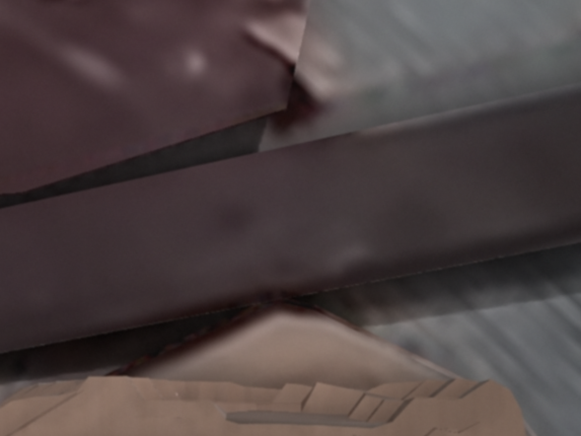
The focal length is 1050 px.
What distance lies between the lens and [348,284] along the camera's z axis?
15.4cm

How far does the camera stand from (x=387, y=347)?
0.15 m

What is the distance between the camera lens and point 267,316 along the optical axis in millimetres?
152

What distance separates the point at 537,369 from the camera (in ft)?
0.55

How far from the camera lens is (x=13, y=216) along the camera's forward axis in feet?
0.51

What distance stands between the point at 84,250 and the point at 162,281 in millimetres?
13

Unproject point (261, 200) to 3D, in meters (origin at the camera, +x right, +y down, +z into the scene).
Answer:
(-0.004, -0.003, 0.156)

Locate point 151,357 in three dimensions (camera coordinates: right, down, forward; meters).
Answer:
(-0.020, 0.020, 0.151)

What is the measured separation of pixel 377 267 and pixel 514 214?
21mm

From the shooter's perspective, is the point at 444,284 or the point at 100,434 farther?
the point at 444,284

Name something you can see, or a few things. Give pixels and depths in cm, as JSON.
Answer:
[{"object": "long chisel", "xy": [561, 151], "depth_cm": 15.6}]

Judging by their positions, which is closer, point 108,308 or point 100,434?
point 100,434

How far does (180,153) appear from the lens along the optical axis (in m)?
0.17

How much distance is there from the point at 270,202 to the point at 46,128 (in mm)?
36

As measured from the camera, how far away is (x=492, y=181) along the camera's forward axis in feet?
0.51

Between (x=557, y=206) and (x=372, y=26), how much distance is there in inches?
1.64

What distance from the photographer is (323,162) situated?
0.16 metres
